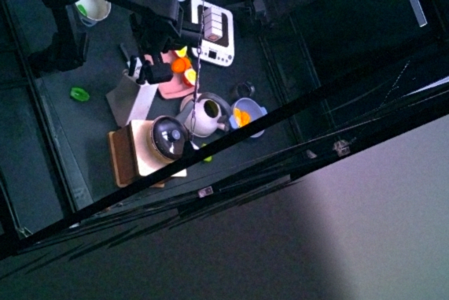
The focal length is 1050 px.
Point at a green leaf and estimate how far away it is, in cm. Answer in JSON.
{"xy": [74, 91], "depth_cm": 267.4}
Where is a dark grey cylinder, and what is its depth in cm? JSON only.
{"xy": [233, 92], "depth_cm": 303.1}
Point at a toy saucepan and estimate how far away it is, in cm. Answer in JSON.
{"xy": [152, 149], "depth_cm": 261.6}
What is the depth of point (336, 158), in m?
3.272
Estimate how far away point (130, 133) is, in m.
2.630
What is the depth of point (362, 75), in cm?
166.3
